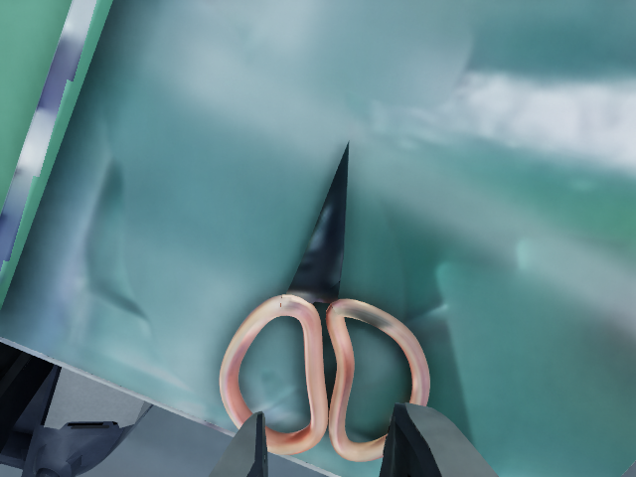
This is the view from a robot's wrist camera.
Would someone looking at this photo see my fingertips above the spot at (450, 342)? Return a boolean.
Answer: False.
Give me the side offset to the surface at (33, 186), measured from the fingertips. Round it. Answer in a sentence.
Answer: The TCP must translate sideways to align with the surface at (33, 186), by 9 cm left.
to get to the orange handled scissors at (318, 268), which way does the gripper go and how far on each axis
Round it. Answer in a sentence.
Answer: The TCP reaches the orange handled scissors at (318, 268) after a tool-frame translation of 0 cm left, 2 cm up and 5 cm forward.
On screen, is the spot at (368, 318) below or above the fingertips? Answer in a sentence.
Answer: The spot at (368, 318) appears above the fingertips in the image.
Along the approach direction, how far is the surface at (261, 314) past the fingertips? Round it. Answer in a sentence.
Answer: Moving straight along its axis, the tool tip reaches the level of the surface at (261, 314) after 4 cm.
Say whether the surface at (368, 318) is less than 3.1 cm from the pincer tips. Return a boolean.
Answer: false
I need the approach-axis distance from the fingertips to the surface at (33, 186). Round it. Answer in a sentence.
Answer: Depth-wise, along the approach, the surface at (33, 186) lies in front of the fingers by 4 cm.
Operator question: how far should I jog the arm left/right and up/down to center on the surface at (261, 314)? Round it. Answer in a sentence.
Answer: To center the surface at (261, 314) on the tool axis, the gripper moves 2 cm left and 1 cm up.
